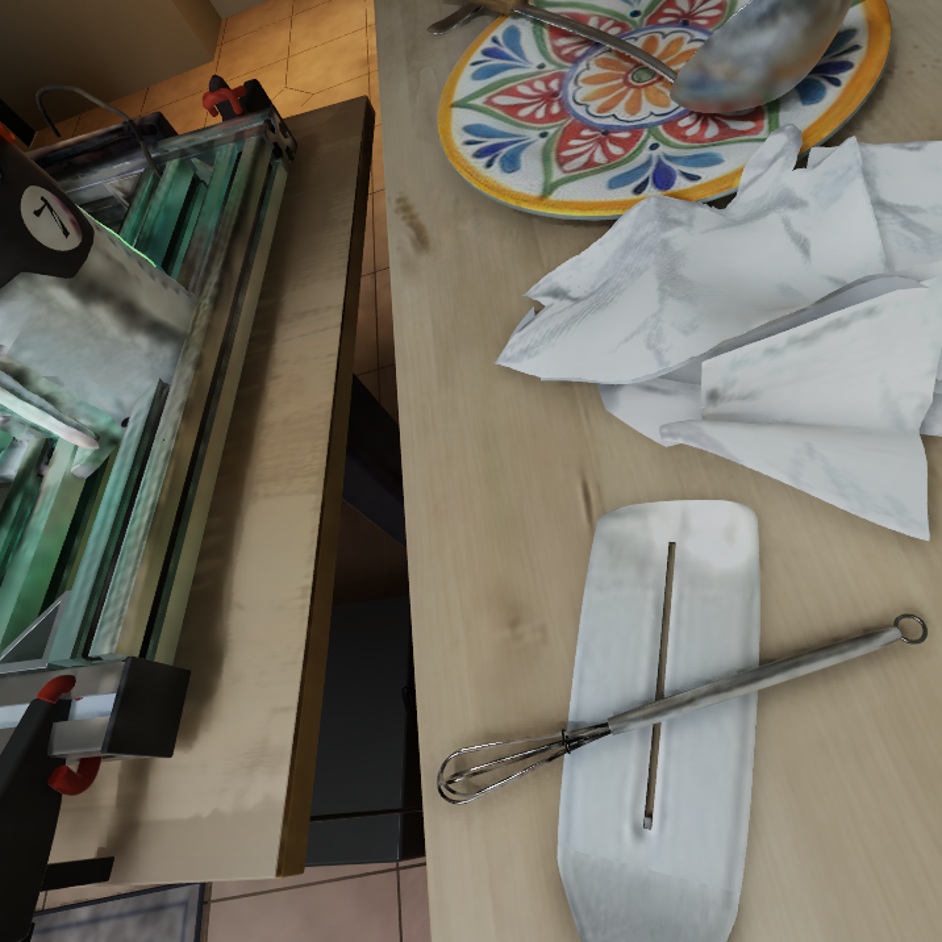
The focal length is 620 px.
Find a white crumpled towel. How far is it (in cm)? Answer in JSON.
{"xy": [705, 303], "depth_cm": 24.6}
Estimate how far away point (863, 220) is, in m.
0.25
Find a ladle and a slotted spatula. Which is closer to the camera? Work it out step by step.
Ladle: at (793, 30), depth ≈ 27.7 cm
Slotted spatula: at (687, 866), depth ≈ 19.4 cm
Compare the depths: 19.4 < 27.7
Closer to the camera: slotted spatula
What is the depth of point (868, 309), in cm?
21.0
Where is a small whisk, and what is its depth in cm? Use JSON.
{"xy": [619, 722], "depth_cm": 21.1}
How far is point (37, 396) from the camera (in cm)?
34.7
